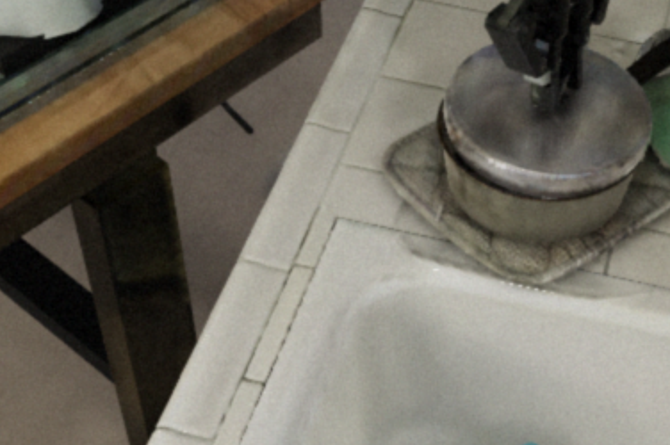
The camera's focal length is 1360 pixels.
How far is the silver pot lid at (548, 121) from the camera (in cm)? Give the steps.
Real size: about 15.3 cm
Edges: (443, 116), (652, 127)
Size in pixels = sqrt((652 - 443)^2 + (127 - 116)^2) = 209 px
Distance = focal length * real size / size in pixels = 1360 * 15.3 / 209 = 99.6 cm
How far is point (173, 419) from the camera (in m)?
0.91
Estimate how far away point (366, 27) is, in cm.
118.0
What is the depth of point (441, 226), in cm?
102.3
